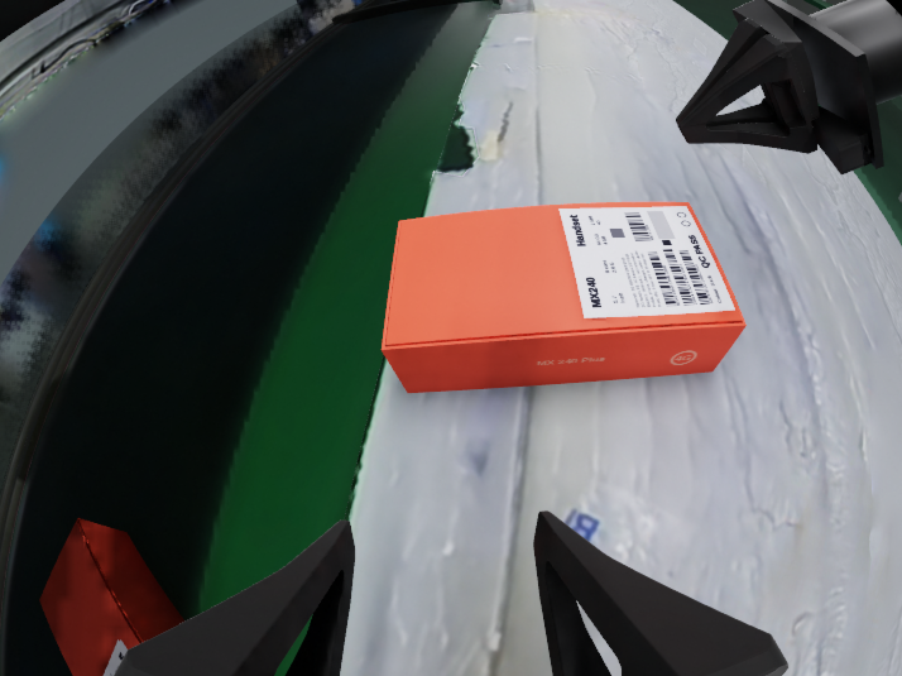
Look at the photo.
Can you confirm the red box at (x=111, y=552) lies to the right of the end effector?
No.
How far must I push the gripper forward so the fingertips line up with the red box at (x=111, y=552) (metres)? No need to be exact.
0.05 metres.
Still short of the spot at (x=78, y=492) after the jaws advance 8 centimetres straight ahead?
Yes.
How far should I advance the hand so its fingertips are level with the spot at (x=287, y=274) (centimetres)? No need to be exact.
24 centimetres.
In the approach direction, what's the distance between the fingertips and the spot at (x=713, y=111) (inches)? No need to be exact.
4 inches.
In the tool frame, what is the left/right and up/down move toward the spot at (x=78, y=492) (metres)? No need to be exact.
Left 0.33 metres, down 0.11 metres.
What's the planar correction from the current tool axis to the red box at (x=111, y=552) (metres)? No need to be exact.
Left 0.22 metres, down 0.10 metres.
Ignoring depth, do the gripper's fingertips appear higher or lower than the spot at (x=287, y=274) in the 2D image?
Lower.
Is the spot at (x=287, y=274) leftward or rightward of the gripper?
Left.
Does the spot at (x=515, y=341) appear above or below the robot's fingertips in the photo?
Above.
